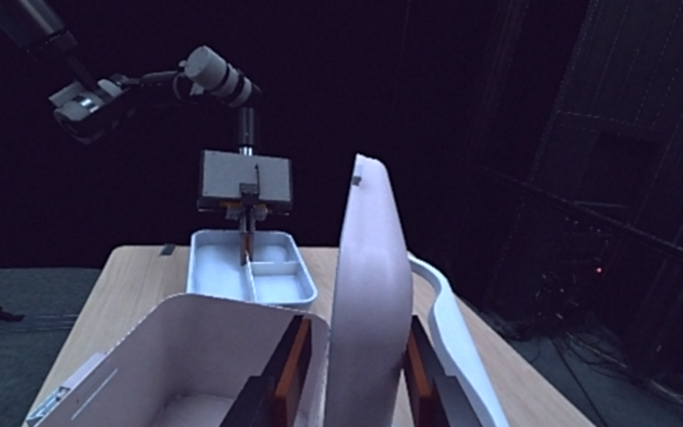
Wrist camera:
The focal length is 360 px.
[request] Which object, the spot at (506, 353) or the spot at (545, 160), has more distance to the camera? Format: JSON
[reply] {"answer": "spot at (545, 160)"}
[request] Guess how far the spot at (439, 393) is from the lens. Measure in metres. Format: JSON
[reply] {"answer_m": 0.08}
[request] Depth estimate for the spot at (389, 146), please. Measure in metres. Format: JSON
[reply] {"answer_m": 1.81}
